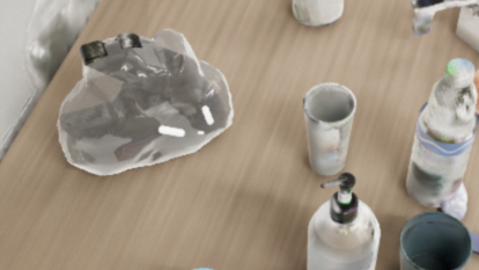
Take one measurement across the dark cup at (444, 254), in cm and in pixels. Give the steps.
Real span ≈ 7.2 cm
Opposite edges: (400, 254), (470, 254)
Span in pixels = 470 − 400 = 70 px
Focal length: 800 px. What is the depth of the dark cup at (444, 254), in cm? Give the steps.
Distance = focal length × real span ÷ span in pixels = 800 × 7.2 ÷ 70 = 82.3 cm
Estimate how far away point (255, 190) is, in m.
0.94
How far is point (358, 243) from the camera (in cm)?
76.4
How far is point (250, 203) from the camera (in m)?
0.93
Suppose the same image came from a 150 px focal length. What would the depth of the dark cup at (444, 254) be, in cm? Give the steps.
Distance = focal length × real span ÷ span in pixels = 150 × 7.2 ÷ 70 = 15.4 cm
